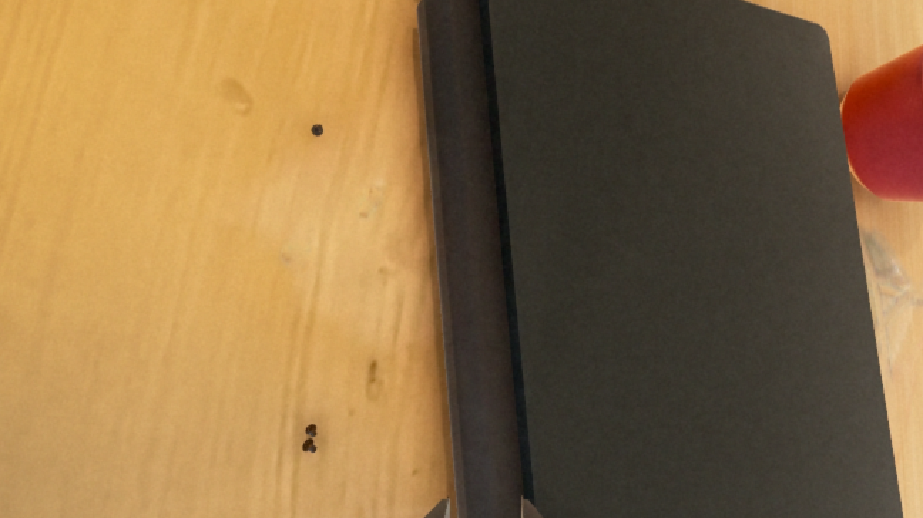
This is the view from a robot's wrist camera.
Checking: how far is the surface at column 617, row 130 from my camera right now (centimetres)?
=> 20.0
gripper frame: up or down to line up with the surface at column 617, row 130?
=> up
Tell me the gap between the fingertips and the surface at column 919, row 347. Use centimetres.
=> 36.0
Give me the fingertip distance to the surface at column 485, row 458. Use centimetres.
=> 2.6
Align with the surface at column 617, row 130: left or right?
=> right
